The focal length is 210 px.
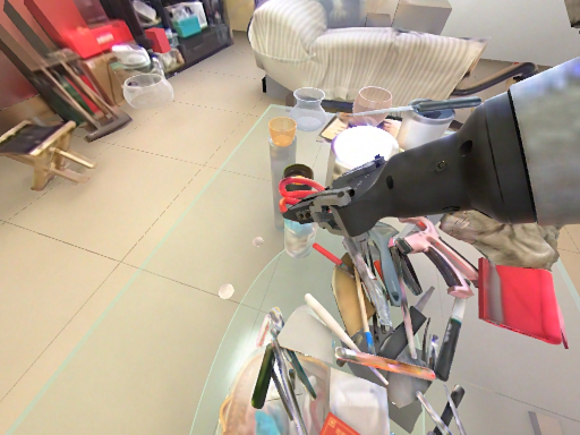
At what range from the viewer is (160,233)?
34.02 inches

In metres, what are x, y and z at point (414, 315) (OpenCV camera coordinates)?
(0.172, 0.136, 0.284)

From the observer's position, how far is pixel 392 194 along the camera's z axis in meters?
0.138

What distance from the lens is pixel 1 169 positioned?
1089mm

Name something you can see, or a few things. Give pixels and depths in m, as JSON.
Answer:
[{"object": "black handled knife", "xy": [450, 104], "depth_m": 0.368}, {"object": "red holder", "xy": [513, 292], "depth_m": 0.279}, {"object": "red scissors", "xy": [289, 199], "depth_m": 0.265}]

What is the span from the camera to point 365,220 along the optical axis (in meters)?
0.144

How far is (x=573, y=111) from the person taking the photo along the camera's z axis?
0.248 feet

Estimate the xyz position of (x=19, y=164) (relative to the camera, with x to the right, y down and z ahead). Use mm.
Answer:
(-1462, -285, 1112)

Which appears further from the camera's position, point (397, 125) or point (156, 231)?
point (156, 231)

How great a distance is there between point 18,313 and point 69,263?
184 mm

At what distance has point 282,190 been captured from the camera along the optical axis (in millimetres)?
272

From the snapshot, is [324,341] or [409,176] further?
[324,341]

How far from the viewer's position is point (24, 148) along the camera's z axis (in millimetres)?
855

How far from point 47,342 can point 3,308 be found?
9.07 inches

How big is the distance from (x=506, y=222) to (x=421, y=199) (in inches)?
1.58

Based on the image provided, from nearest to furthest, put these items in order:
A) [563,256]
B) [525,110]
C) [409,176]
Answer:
[525,110] < [409,176] < [563,256]

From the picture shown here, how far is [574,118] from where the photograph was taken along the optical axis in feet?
0.247

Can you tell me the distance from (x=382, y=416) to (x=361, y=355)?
54 millimetres
